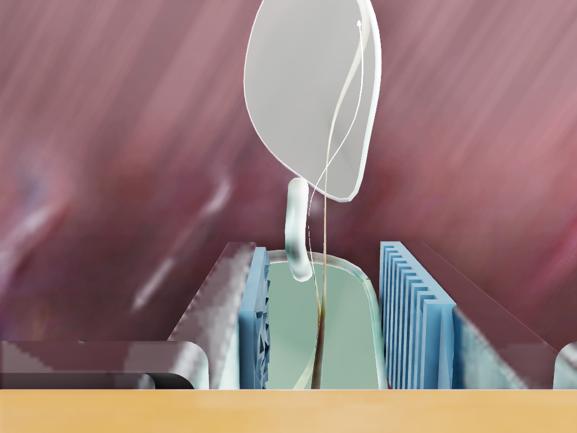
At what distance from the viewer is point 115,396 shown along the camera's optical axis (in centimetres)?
3.1

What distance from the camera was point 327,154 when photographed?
0.385 ft

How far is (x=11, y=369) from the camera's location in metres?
0.042

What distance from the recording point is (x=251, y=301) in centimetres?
8.2

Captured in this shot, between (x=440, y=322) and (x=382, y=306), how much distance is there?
0.037m

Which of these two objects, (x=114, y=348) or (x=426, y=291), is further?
(x=426, y=291)

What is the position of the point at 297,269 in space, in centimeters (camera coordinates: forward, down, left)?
(11.1, 1.0, -0.2)

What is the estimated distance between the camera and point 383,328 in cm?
11.4

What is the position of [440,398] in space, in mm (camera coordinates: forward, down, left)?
(31, 10, -8)

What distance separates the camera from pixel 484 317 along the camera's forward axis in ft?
0.240

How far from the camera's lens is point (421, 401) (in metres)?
0.031

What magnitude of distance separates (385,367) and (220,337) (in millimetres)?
54

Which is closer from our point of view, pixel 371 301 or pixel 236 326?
pixel 236 326

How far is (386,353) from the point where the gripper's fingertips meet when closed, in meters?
0.017

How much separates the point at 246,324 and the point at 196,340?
0.041 ft

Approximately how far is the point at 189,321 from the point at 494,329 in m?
0.037

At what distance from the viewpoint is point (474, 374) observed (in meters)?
0.068

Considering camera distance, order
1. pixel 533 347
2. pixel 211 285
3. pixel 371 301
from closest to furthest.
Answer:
pixel 533 347 → pixel 211 285 → pixel 371 301

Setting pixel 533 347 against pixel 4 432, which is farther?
pixel 533 347

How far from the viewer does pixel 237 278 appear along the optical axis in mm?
91

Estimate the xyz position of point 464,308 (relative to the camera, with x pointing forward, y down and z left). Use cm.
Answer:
(7.7, 1.2, -2.3)

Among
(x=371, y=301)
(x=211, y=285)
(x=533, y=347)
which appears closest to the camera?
(x=533, y=347)

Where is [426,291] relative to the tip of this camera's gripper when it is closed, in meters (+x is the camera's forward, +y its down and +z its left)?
(-0.036, -0.006, -0.012)

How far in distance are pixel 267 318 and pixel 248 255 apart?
1.5cm

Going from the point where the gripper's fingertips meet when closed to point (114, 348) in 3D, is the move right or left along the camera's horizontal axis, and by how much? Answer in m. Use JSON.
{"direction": "left", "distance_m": 0.022}
